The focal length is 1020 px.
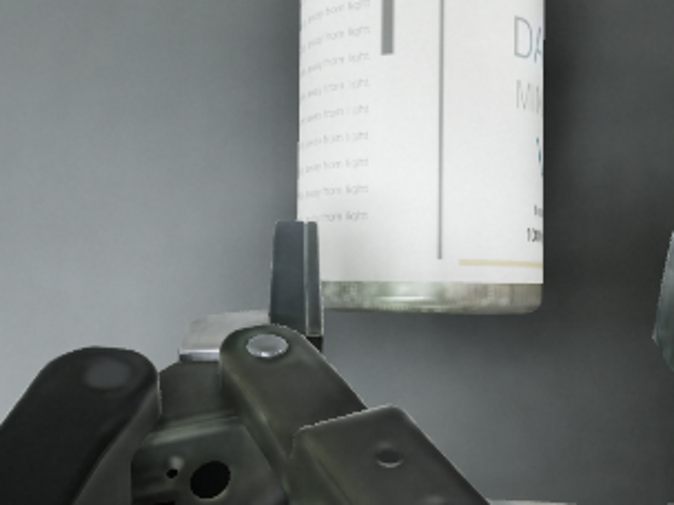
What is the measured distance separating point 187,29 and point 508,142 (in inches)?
3.42

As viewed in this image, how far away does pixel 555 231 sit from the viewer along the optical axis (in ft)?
0.780

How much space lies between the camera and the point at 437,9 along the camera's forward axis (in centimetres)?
18.7

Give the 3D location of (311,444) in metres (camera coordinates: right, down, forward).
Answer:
(-0.002, 0.019, 0.099)

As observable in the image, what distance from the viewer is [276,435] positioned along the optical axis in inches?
4.25

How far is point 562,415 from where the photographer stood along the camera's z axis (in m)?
0.236

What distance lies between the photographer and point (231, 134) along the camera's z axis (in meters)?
0.236

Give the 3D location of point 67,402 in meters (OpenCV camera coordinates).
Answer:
(-0.029, 0.016, 0.110)

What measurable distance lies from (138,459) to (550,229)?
144 millimetres

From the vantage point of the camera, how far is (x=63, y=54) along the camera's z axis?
236mm

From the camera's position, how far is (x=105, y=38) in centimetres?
23.6

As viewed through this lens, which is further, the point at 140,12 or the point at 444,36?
the point at 140,12

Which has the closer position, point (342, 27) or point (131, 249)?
point (342, 27)

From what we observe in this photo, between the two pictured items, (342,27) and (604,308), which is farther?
(604,308)

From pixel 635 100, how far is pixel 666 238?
0.033 meters

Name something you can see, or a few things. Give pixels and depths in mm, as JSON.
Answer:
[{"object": "white pill bottle", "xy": [393, 80], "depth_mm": 188}]

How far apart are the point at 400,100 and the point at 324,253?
0.032m

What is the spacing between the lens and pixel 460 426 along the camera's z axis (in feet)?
0.773
